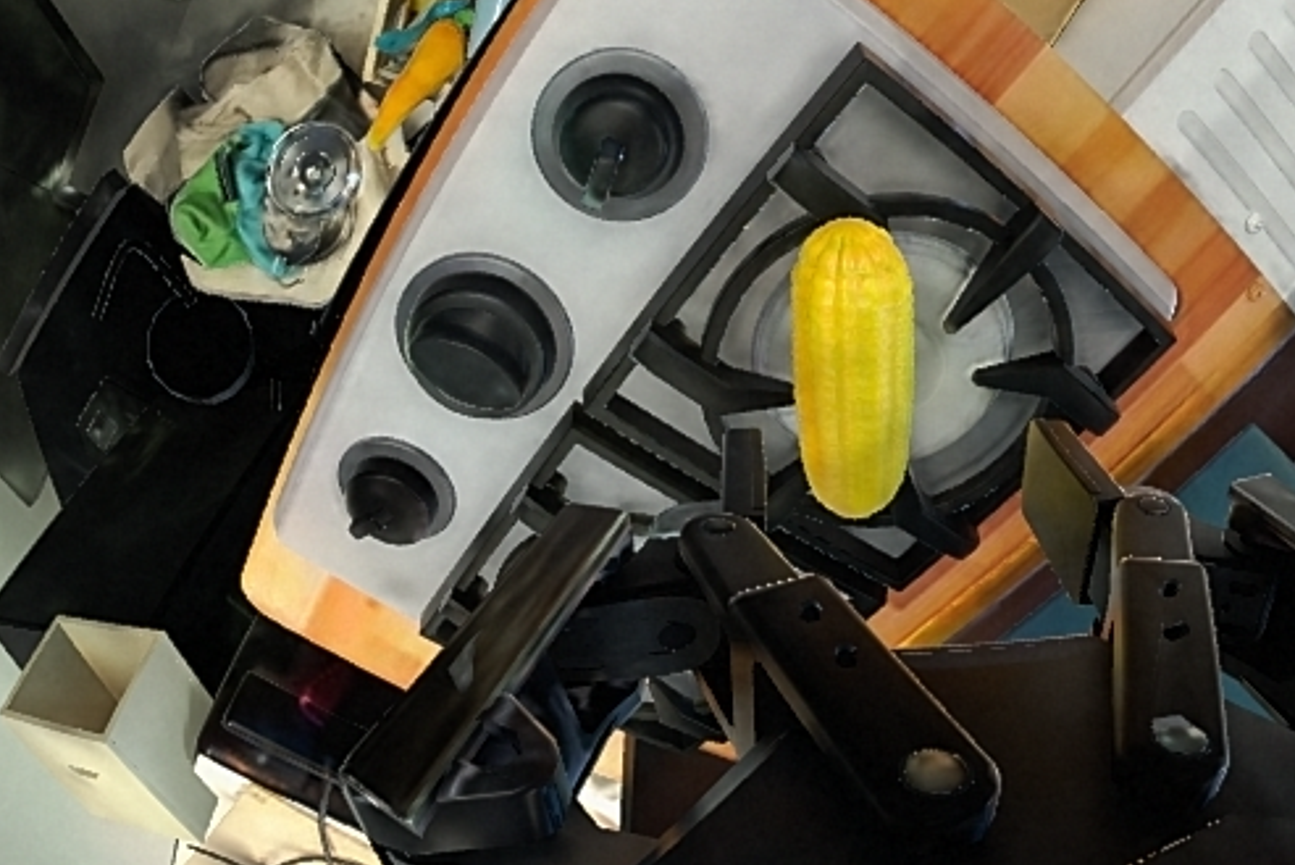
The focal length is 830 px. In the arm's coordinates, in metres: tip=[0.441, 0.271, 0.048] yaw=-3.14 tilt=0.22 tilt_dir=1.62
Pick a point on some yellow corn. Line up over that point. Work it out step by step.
Yellow corn: pixel (849, 256)
Spot straight below the gripper: (871, 370)
Error right in the picture ≈ -0.006 m
Error up in the picture ≈ 0.028 m
Picture right, in the arm's axes = (cos(yaw), sin(yaw)) = (cos(-3.14), sin(-3.14)) = (-1.000, -0.002)
Picture up, in the arm's axes = (-sin(yaw), cos(yaw)) = (0.002, -1.000)
Move = error right * picture right + error up * picture up = -0.006 * (-1.000, -0.002) + 0.028 * (0.002, -1.000) = (0.006, -0.028) m
Goal = tip + move = (0.441, 0.271) + (0.006, -0.028) = (0.447, 0.243) m
Distance to move = sqrt(0.006^2 + (-0.028)^2) = 0.029 m
Already lined up (within 0.02 m)? 0.029 >= 0.02, so no
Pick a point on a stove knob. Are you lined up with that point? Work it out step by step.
Stove knob: pixel (495, 329)
Spot straight below the gripper: (871, 370)
Error right in the picture ≈ -0.104 m
Error up in the picture ≈ -0.007 m (measured parallel to the ground, though from here the point appears above the landing spot)
Picture right, in the arm's axes = (cos(yaw), sin(yaw)) = (cos(-3.14), sin(-3.14)) = (-1.000, -0.002)
Picture up, in the arm's axes = (-sin(yaw), cos(yaw)) = (0.002, -1.000)
Move = error right * picture right + error up * picture up = -0.104 * (-1.000, -0.002) + (-0.007) * (0.002, -1.000) = (0.104, 0.007) m
Goal = tip + move = (0.441, 0.271) + (0.104, 0.007) = (0.545, 0.278) m
Distance to move = sqrt(0.104^2 + 0.007^2) = 0.104 m
Lined up (within 0.02 m)? 0.104 >= 0.02, so no
